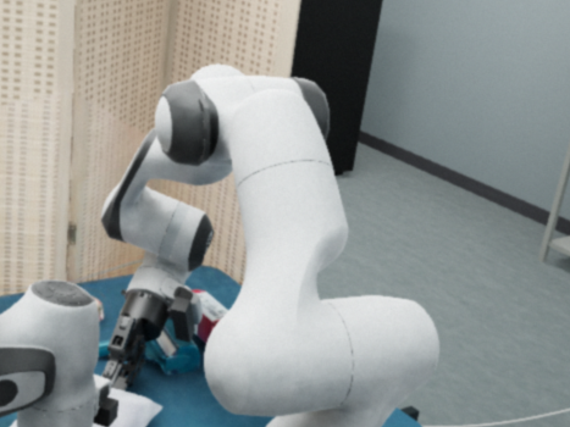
1. Depth ordering question: the spot at pixel (282,187) in front of the spot at pixel (116,46) relative to the camera? Write 1 for yes and 0 for no.
1
2. Of the two, the spot at pixel (79,68) and the spot at pixel (236,382), which is closest to the camera? Answer in a sentence.
When the spot at pixel (79,68) and the spot at pixel (236,382) are compared by distance to the camera, the closer is the spot at pixel (236,382).
3. From the camera's point of view, is the spot at pixel (263,199) more than 40 cm away? Write 1 for yes and 0 for no.
1
4. If I drew a straight line from the spot at pixel (263,199) to the spot at pixel (236,382), how long would it be? Answer in a sentence.
The actual distance between the spot at pixel (263,199) and the spot at pixel (236,382) is close to 20 cm.
